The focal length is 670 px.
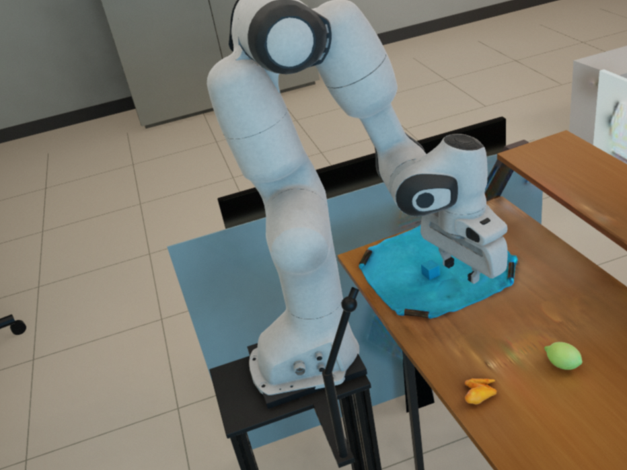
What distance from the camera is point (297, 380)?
1.293 m

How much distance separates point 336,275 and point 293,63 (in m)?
0.429

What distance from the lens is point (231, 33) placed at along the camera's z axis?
105.5 centimetres

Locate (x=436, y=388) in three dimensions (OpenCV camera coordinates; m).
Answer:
(0.218, 0.273, 1.190)

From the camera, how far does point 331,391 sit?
1.062m

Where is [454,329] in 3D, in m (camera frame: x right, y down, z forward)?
(0.276, 0.184, 1.305)

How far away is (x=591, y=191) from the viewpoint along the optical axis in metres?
1.405

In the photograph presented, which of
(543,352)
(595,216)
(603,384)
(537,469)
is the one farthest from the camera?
(595,216)

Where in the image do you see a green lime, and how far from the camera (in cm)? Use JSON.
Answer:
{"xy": [560, 358], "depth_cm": 115.6}

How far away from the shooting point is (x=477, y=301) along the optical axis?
135.9cm

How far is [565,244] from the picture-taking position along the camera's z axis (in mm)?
1470

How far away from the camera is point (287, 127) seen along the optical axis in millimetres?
1049

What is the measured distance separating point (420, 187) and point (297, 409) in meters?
0.473

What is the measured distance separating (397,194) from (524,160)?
1.694ft

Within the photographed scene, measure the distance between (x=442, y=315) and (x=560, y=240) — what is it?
0.357 meters

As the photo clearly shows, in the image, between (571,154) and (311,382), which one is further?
(571,154)

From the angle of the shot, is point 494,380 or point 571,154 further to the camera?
point 571,154

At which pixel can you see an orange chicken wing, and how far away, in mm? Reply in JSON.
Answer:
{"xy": [475, 384], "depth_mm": 1164}

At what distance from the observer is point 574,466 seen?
1.020 meters
